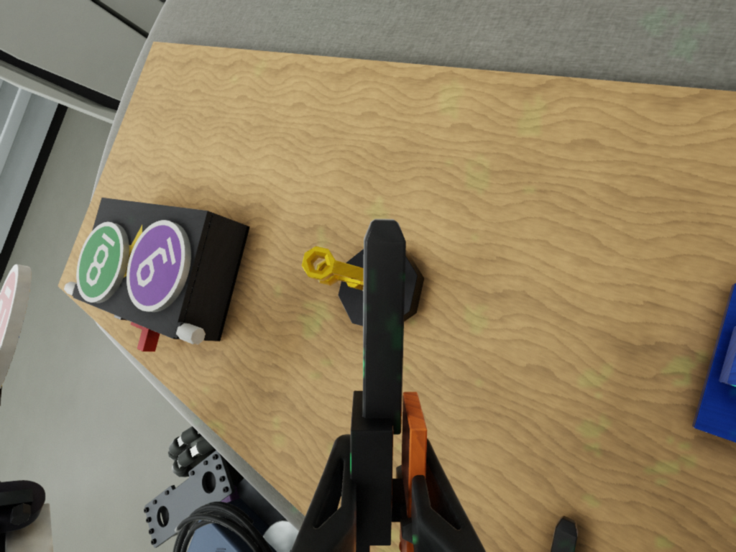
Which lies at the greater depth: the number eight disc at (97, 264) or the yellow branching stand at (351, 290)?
the number eight disc
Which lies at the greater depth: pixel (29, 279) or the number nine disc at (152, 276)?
the number nine disc at (152, 276)
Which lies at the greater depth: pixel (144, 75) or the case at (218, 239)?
pixel (144, 75)
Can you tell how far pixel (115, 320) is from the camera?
35.7 cm
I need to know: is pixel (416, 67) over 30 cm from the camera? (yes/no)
no
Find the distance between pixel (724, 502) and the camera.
14.6 cm
